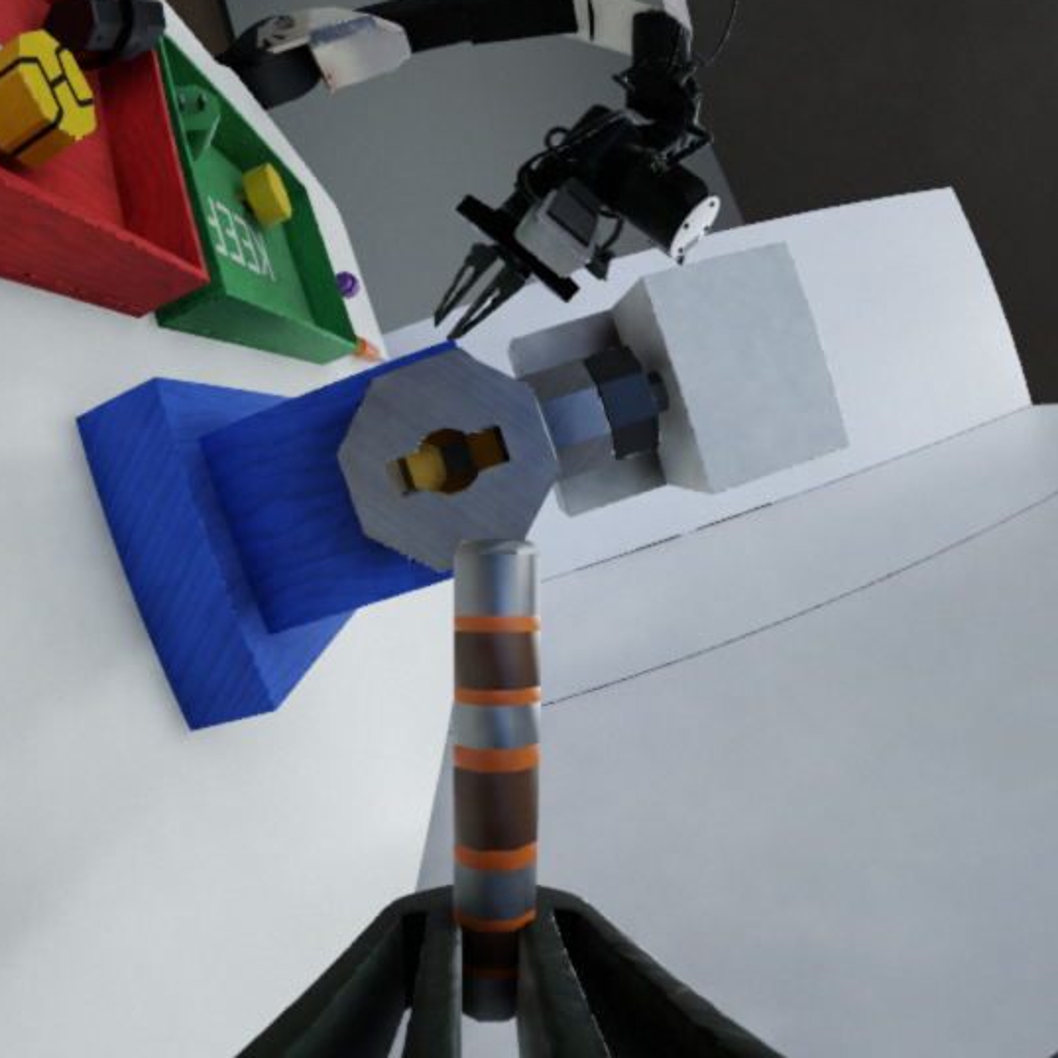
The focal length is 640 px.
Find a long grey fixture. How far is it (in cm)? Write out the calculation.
Position in the image: (404, 478)
Edge pixels: (350, 496), (601, 404)
Size in the image = sqrt((601 - 350)^2 + (496 - 404)^2) = 267 px
True size ≈ 5.9 cm
Distance from the camera = focal length * true size / size in the image = 640 * 5.9 / 267 = 14.1 cm
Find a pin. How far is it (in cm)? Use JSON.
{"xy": [482, 840], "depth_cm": 5.3}
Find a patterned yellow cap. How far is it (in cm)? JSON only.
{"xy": [22, 79], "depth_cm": 10.6}
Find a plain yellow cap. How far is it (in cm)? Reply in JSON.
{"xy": [260, 183], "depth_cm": 34.0}
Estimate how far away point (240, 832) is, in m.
0.170
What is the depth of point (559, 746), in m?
0.410
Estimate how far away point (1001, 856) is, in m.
0.160
